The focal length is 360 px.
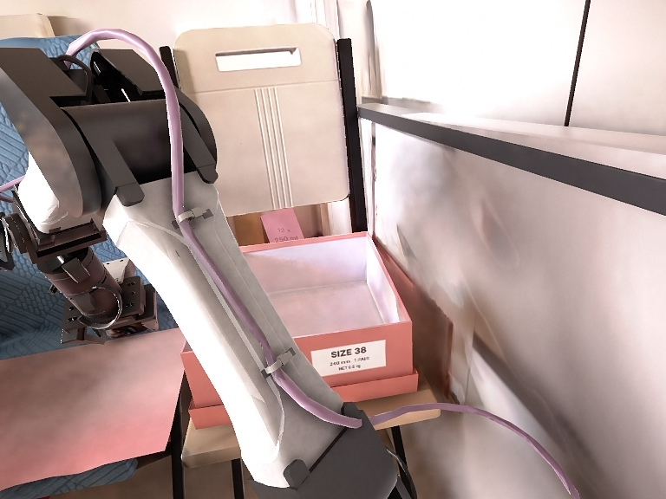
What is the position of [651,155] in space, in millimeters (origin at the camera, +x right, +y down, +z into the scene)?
(184, -54, 211)

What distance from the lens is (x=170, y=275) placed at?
217 mm

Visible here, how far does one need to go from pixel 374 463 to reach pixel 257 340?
4.38 inches

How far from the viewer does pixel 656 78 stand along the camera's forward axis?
0.833 feet

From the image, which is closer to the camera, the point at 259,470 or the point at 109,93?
the point at 259,470

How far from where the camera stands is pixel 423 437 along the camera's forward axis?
0.672 metres

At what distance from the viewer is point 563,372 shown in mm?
304

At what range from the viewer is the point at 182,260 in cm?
21.4

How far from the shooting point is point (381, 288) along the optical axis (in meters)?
0.641

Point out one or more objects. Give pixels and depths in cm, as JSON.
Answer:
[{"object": "pink shoe box lid", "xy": [378, 385], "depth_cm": 49.6}]

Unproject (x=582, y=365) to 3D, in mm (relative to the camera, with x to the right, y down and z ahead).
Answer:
(194, 90, 283)

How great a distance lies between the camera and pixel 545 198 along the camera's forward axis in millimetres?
292

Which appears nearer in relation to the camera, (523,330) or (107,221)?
(107,221)

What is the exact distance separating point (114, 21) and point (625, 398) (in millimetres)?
1749

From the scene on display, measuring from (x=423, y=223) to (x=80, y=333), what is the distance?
52.0 cm

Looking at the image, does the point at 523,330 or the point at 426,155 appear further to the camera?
the point at 426,155

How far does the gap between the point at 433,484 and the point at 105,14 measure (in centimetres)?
175.7

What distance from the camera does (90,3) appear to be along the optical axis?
1301mm
